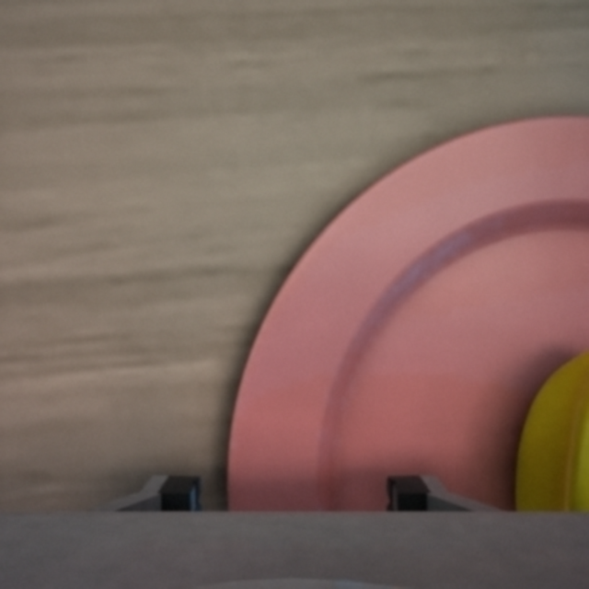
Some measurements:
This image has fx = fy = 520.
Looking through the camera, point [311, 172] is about 184 millimeters away.
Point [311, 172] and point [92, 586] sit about 141 millimeters from each other.
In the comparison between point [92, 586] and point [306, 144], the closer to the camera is point [92, 586].
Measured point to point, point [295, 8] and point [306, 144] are 47 millimeters apart.
